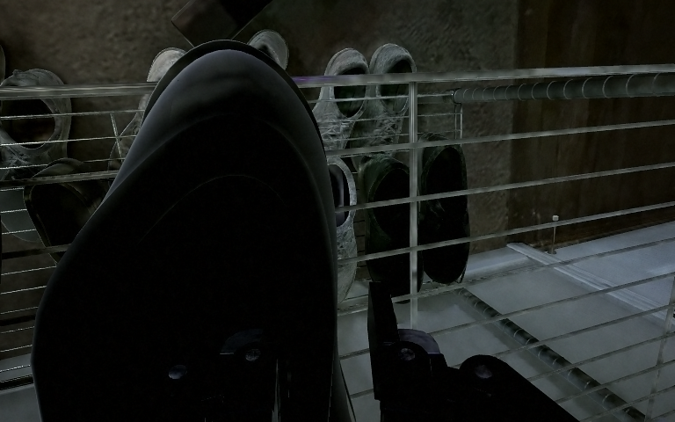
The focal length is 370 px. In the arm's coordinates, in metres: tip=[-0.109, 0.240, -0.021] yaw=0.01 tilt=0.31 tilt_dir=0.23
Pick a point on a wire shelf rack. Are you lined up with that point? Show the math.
Wire shelf rack: at (638, 86)
Where the gripper would land: (328, 299)
Offset right in the image ≈ 0.374 m
Offset up in the image ≈ 0.097 m
Image right, in the arm's axes = (cos(yaw), sin(yaw)) = (cos(0.01), sin(0.01)) = (1.000, 0.010)
Image up, in the arm's axes = (-sin(yaw), cos(yaw)) = (-0.010, 1.000)
Move = offset right * image right + offset up * image up = 0.374 * (1.000, 0.010) + 0.097 * (-0.010, 1.000) = (0.373, 0.101) m
New position = tip + move = (-0.109, 0.240) + (0.373, 0.101) = (0.264, 0.341) m
Distance to move = sqrt(0.373^2 + 0.101^2) = 0.386 m
Lined up (within 0.02 m)? 0.386 >= 0.02, so no
